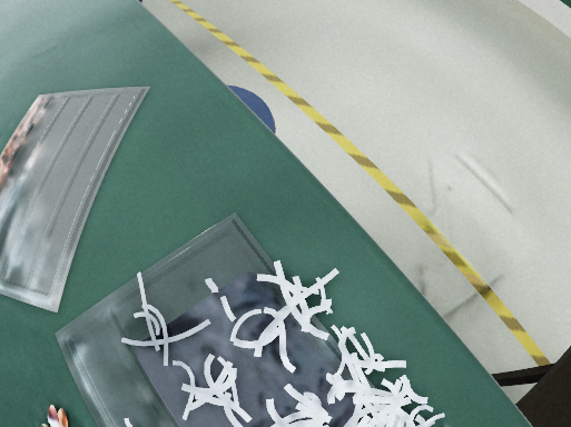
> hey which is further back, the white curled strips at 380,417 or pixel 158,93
Pixel 158,93 sits farther back.
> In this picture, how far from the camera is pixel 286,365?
7.9 inches or so.
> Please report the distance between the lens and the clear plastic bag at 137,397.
Its depth is about 7.5 inches.
